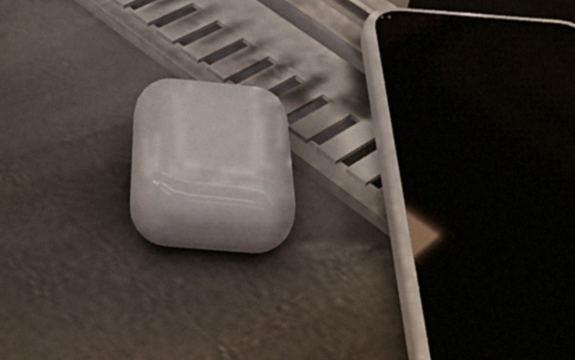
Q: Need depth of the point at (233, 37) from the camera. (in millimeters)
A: Its depth is about 398 mm.
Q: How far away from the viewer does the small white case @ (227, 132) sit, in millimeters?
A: 337 mm from the camera.
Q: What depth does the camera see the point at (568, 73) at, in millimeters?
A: About 389 mm from the camera.
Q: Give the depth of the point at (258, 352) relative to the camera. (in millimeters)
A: 314 mm, roughly.
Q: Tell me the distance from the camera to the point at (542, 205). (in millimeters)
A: The point at (542, 205) sits about 346 mm away.
